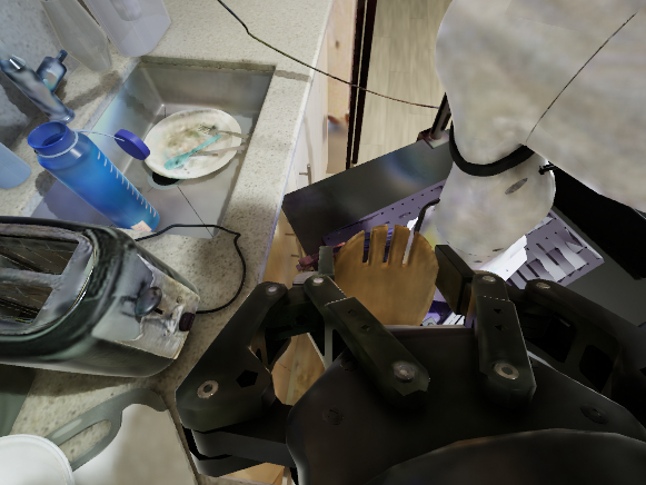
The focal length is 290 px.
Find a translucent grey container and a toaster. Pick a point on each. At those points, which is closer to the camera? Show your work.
Translucent grey container: at (79, 25), depth ≈ 65.5 cm
Toaster: at (101, 323), depth ≈ 27.8 cm
Depths: 27.8 < 65.5
Answer: toaster
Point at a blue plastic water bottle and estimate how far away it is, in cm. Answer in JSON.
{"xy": [128, 205], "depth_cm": 62.5}
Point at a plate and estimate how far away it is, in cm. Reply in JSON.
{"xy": [162, 146], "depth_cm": 83.6}
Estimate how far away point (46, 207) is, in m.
0.62
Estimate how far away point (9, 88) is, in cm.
62.1
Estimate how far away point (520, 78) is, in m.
0.21
